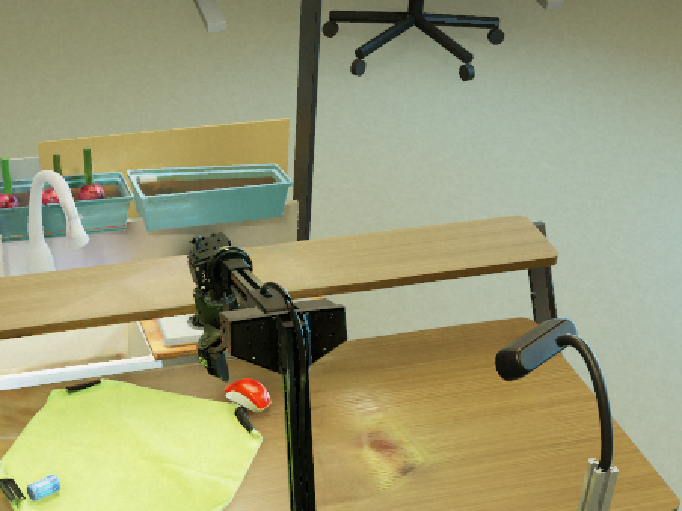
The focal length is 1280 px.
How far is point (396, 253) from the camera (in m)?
1.72
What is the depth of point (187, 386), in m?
1.70
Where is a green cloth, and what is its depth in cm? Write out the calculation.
Pixel: (116, 436)
Endpoints: (13, 442), (239, 485)
Apparent size = sqrt((239 - 13)^2 + (485 - 442)^2) = 230 px
Real size ≈ 29.3 cm
Distance from the camera = focal length * real size / apparent size = 1280 * 29.3 / 230 = 163.1 cm
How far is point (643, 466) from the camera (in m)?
1.56
